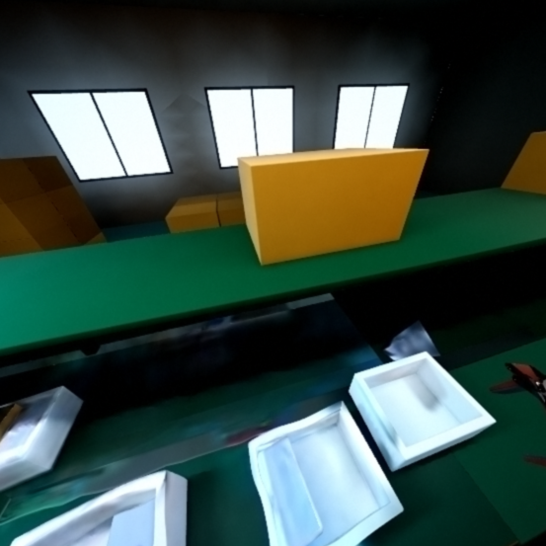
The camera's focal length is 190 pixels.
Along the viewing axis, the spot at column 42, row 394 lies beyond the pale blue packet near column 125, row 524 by 19.9 cm.
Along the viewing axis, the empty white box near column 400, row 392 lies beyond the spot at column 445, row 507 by 16.9 cm.
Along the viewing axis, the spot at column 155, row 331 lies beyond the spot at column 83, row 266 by 38.4 cm.
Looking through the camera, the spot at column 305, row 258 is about 48.2 cm away.
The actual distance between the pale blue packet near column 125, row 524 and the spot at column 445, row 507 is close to 68.0 cm.
